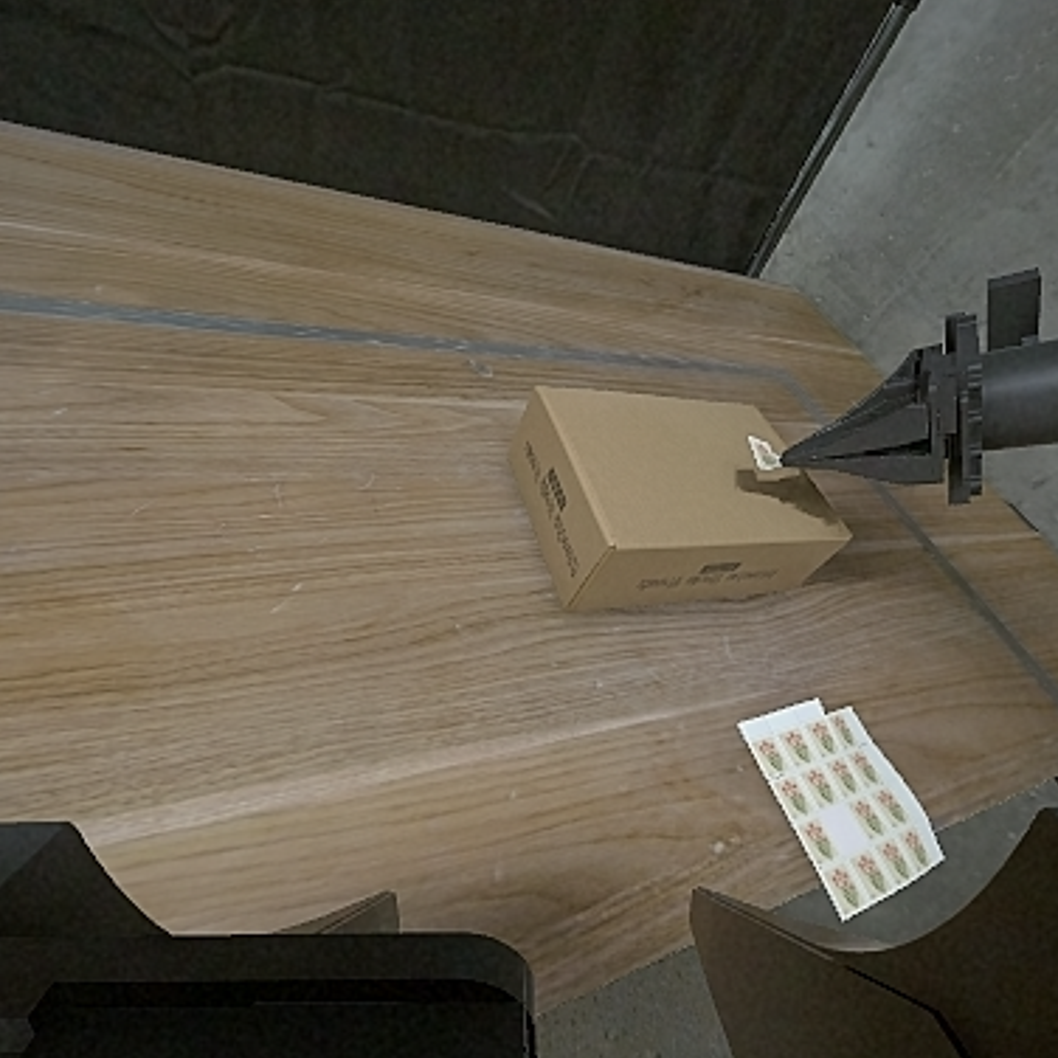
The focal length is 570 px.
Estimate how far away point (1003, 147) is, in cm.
68.7
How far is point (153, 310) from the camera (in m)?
0.419
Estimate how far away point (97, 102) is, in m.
0.541
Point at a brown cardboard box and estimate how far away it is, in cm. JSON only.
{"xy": [679, 468], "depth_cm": 38.7}
